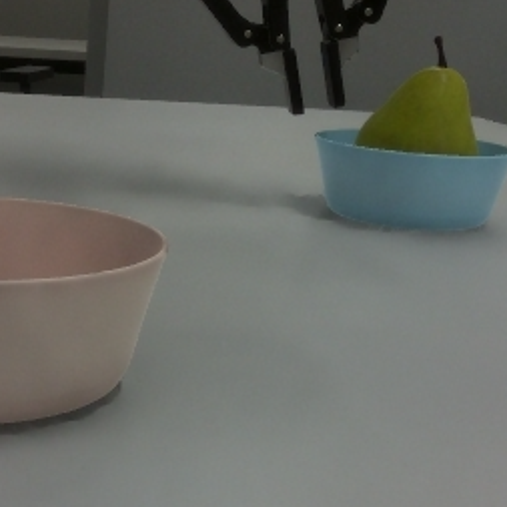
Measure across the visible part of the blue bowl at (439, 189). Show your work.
True size ≈ 10.4 cm
Edges: (321, 173), (500, 190)
Size in pixels = √((500 − 321)² + (190 − 173)²) = 180 px
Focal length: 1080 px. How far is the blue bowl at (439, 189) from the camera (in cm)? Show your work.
Distance = focal length × true size / size in pixels = 1080 × 10.4 / 180 = 62.4 cm
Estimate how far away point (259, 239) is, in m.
0.57
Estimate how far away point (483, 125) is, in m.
1.28
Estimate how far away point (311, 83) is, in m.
1.84
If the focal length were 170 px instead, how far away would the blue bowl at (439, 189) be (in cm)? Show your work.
Distance = focal length × true size / size in pixels = 170 × 10.4 / 180 = 9.8 cm
